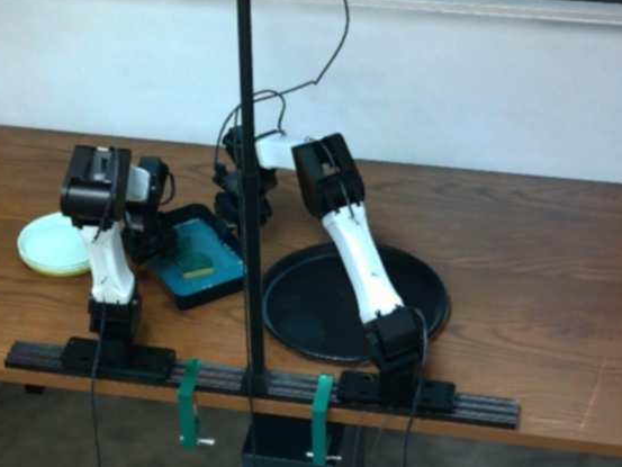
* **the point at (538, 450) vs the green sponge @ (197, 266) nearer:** The green sponge @ (197, 266).
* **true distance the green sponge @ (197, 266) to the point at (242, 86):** 0.68 m.
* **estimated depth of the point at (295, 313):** 2.76 m.
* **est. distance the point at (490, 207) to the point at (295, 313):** 0.53 m.
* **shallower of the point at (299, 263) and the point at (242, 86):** The point at (242, 86).
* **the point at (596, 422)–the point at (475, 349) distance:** 0.27 m.
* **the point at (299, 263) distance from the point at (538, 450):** 0.96 m.
